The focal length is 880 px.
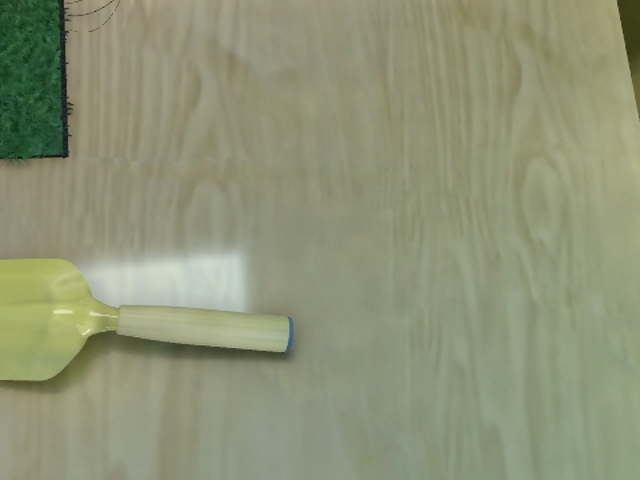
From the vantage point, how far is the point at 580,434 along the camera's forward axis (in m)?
0.509

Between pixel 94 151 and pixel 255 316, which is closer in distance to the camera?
pixel 255 316

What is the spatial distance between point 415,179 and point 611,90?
0.151 metres

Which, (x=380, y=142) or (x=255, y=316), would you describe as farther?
(x=380, y=142)

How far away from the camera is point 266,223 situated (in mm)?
522

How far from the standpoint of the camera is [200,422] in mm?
481

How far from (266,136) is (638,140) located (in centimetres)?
24.1

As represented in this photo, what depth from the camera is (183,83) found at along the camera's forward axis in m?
0.542

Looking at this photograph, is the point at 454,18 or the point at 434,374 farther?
the point at 454,18

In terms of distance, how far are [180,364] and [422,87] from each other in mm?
232

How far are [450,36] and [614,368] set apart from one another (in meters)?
0.233

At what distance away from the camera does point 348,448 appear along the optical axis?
488 millimetres

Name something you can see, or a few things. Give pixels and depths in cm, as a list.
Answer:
- yellow shovel [51, 299]: 46.1 cm

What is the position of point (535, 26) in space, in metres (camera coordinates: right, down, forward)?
(0.143, -0.142, 0.591)

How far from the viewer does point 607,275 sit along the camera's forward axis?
0.542 m

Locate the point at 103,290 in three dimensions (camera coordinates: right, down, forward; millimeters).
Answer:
(-123, 28, 496)

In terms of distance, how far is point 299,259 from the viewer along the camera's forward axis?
518mm

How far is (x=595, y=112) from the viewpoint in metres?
0.577
